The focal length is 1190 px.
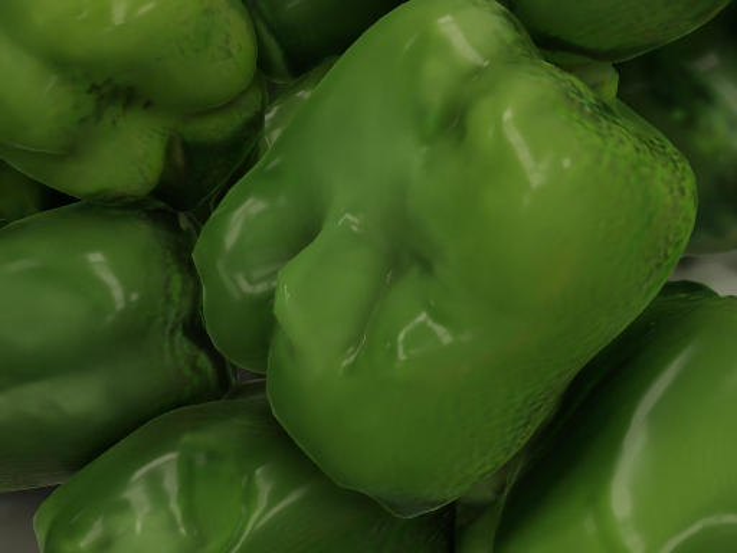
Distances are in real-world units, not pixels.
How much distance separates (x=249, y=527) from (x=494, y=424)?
0.215ft

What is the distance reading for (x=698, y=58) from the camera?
11.87 inches

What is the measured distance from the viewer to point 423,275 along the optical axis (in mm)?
247

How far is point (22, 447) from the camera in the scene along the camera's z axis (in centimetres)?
33.0

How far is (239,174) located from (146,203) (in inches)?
1.12

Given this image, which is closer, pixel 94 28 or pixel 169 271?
pixel 94 28

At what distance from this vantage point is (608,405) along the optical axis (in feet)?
0.905

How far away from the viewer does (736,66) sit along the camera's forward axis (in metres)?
0.299

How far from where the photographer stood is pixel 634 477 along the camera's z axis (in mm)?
264

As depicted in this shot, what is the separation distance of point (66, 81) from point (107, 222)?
4.8 centimetres

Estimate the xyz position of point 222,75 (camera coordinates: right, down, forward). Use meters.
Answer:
(-0.037, -0.051, 0.303)

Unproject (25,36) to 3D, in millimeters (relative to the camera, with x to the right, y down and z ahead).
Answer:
(-83, -58, 290)

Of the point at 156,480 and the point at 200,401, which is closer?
the point at 156,480

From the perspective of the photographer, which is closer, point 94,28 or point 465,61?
point 465,61

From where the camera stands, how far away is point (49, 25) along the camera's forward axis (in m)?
0.286

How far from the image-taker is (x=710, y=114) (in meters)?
0.298

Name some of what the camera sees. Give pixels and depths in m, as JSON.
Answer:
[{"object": "green pepper", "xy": [406, 257], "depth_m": 0.251}]
